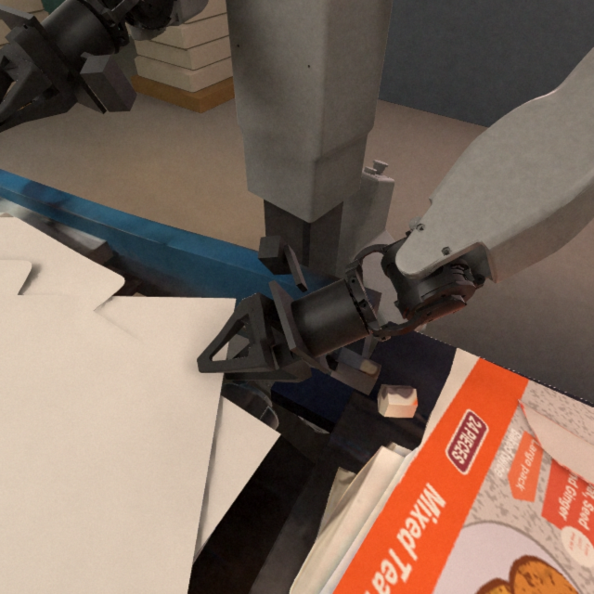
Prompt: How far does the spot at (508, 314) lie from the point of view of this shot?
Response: 59.3 inches

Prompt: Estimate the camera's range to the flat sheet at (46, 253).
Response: 20.0 inches

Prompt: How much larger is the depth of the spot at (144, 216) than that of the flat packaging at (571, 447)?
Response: 58.0 inches

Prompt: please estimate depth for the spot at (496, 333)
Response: 56.7 inches

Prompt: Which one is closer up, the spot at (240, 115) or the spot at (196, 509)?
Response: the spot at (196, 509)

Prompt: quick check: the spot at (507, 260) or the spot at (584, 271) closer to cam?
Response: the spot at (507, 260)

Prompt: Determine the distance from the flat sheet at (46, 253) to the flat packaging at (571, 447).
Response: 26.1 inches

